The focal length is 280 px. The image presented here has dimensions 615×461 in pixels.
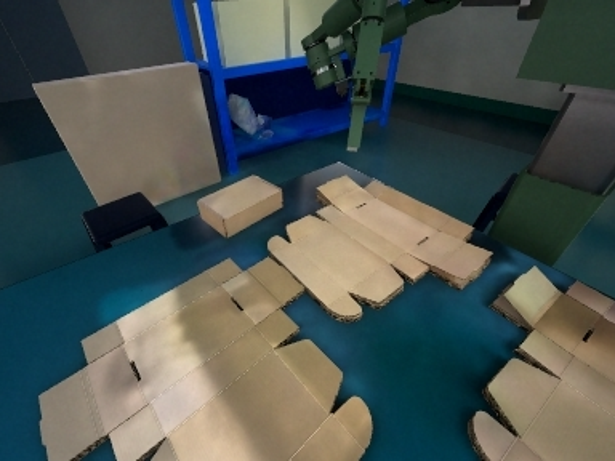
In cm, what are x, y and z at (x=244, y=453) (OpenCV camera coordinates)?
(-7.5, 25.9, 32.2)

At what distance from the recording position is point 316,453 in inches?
12.80

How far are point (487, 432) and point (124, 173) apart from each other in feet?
7.07

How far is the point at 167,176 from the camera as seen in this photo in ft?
6.62

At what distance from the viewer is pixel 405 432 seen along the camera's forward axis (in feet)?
1.18

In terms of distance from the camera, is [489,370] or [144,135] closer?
[489,370]

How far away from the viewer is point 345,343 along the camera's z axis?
448 millimetres

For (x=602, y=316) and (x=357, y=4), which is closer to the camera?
(x=602, y=316)

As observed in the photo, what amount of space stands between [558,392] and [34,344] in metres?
0.77

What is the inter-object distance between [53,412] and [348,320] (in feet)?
1.40

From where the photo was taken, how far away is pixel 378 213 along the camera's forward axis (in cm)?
69.2

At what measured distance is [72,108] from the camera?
1.47 metres

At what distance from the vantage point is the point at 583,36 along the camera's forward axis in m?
0.49

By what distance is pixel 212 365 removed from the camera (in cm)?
39.8

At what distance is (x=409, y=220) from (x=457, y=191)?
1.83 meters

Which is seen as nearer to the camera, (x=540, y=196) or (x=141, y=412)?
(x=141, y=412)

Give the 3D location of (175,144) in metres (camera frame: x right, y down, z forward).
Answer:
(-0.957, -0.615, 1.950)
